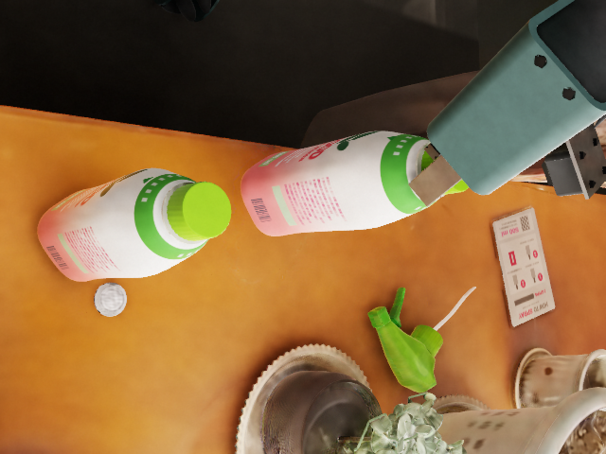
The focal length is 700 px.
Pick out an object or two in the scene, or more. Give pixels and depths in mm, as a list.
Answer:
- green spray nozzle (402, 361): 675 mm
- scalloped saucer (250, 417): 591 mm
- small round disc (101, 288): 522 mm

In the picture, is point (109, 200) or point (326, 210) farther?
point (326, 210)

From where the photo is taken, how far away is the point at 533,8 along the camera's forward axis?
57.97 inches

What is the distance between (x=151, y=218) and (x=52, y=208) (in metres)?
0.143

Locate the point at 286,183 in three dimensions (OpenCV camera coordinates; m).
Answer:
(-0.012, -0.031, 0.488)

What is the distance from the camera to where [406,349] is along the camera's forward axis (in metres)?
0.677

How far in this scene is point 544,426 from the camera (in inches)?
21.91

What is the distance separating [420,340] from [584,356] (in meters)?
0.220

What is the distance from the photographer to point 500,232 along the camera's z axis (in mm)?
826

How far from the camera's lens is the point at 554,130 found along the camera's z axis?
0.896 feet

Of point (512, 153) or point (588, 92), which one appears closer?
point (588, 92)

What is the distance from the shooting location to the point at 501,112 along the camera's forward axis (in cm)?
28.5

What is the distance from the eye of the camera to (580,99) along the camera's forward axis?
0.259 metres

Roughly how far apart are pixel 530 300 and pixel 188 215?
0.600m

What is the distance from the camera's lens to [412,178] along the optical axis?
0.420 m

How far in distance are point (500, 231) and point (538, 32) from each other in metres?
0.587

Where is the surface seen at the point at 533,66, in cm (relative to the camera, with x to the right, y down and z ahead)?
(8.7, -6.1, 26.5)

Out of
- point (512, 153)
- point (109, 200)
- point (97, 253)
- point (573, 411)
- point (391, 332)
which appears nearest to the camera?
point (512, 153)
